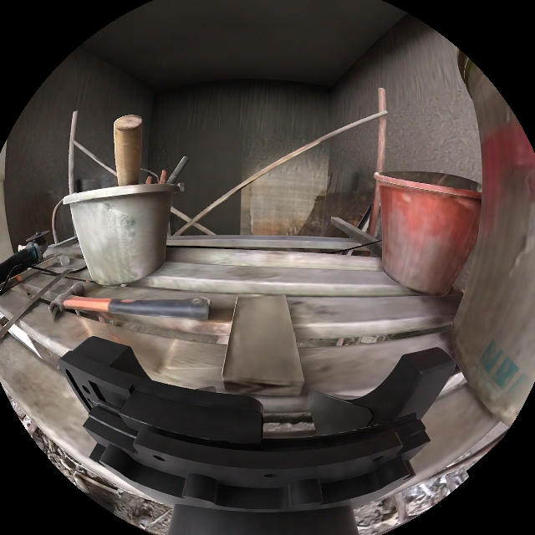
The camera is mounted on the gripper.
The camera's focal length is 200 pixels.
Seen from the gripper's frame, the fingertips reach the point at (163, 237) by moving 7 in left, 4 in up and 9 in forward.
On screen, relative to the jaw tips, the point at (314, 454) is lower.
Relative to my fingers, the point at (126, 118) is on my left.
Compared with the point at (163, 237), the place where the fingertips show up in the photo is lower.
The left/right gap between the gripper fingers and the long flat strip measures 16 in left.
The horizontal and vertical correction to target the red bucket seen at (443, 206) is 11 in right and 7 in up.
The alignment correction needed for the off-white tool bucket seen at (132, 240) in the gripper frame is 8 in left and 4 in up.
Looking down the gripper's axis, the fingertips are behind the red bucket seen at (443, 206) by 5 in.
